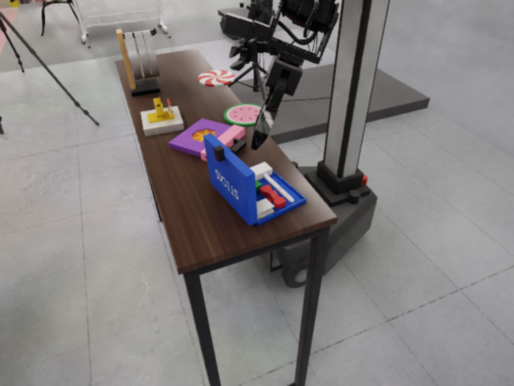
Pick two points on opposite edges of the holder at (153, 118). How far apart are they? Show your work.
Real size ≈ 6.6 cm
Opposite edges: (157, 98), (161, 121)
Size in pixels = sqrt((161 - 157)^2 + (121 - 98)^2) = 23 px
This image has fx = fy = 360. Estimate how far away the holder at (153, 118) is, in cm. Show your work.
Depth = focal length * real size / size in pixels = 360 * 6.6 / 23 = 103.3 cm
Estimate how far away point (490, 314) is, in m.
1.56
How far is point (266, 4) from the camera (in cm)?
148.1
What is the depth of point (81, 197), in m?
2.21
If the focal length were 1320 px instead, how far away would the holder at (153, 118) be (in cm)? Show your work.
Depth = focal length * real size / size in pixels = 1320 * 6.6 / 23 = 378.8 cm
